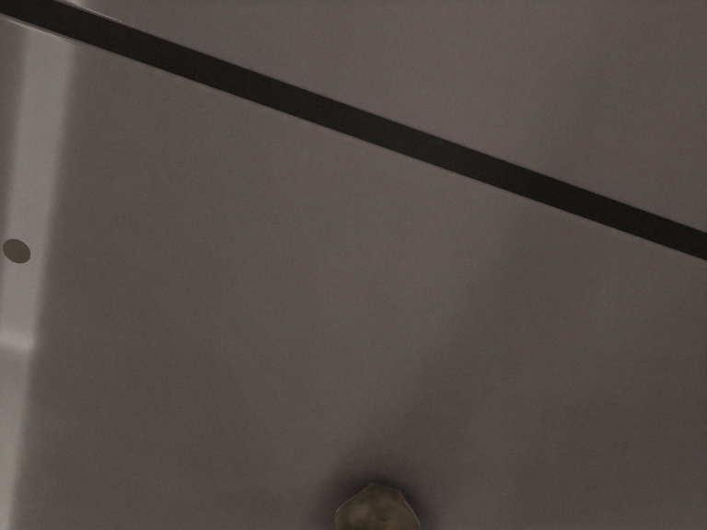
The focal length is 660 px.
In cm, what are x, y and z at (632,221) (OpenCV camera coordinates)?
(3.4, -0.5, 8.0)

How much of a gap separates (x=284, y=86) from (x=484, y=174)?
2.5 cm

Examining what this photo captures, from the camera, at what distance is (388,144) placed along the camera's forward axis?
0.077m

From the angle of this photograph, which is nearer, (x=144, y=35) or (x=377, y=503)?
(x=144, y=35)

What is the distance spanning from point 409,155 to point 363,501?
2.01 inches

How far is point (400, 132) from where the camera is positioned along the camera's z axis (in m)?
0.076

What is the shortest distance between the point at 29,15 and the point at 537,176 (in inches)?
2.34

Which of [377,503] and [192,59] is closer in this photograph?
[192,59]

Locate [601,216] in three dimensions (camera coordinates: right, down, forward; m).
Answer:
(0.030, -0.006, 0.080)

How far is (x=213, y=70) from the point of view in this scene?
0.073m

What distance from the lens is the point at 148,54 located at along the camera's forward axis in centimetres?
7.3

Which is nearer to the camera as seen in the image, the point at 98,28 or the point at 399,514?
the point at 98,28

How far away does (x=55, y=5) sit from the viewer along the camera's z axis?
0.233 ft

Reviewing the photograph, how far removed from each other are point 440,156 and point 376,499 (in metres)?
0.051

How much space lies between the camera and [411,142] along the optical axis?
77 millimetres

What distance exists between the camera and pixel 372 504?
0.095 metres

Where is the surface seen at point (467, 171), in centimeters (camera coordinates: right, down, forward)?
(1.3, -1.1, 7.8)

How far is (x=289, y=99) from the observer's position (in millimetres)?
75

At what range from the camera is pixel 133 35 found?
72mm
